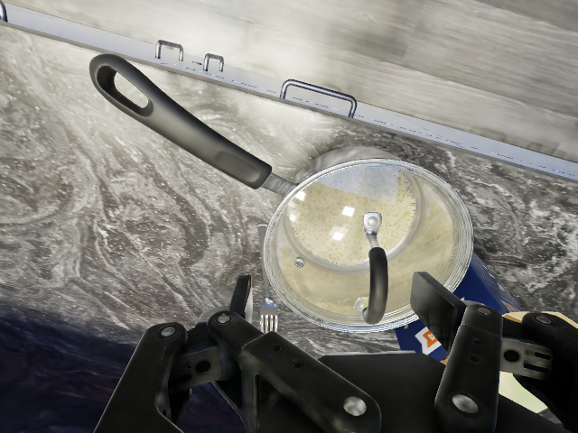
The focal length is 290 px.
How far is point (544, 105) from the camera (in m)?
1.06
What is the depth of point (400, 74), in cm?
104.0
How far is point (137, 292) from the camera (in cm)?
41.4
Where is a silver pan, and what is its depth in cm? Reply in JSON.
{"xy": [182, 122], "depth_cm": 18.5}
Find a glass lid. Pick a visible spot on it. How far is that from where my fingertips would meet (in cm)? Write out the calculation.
Where the fingertips would meet: at (328, 277), depth ≈ 16.7 cm
Glass lid: at (365, 256), depth ≈ 23.1 cm
Forward = object depth - fingertip depth = 23.1 - 16.7 = 6.4 cm
Right of the fingertips ≈ 3.8 cm
Down from the fingertips ≈ -0.3 cm
Distance = √(forward² + right² + down²) = √(6.4² + 3.8² + (-0.3)²) = 7.4 cm
